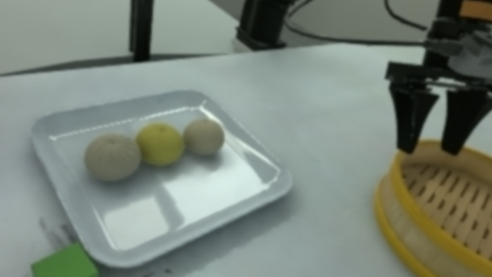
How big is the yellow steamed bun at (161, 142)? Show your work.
Physical span ≈ 4.8 cm
Opposite edges: (140, 151), (181, 134)
Apparent span = √((181 - 140)² + (151 - 134)²) = 44 px
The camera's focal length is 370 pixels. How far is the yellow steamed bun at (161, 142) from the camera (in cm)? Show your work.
Distance = focal length × physical span / apparent span = 370 × 4.8 / 44 = 40.4 cm
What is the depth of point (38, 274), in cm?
26.2
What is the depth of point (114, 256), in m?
0.32
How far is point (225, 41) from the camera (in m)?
0.85
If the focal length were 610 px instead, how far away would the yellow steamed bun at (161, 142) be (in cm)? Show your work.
Distance = focal length × physical span / apparent span = 610 × 4.8 / 44 = 66.5 cm
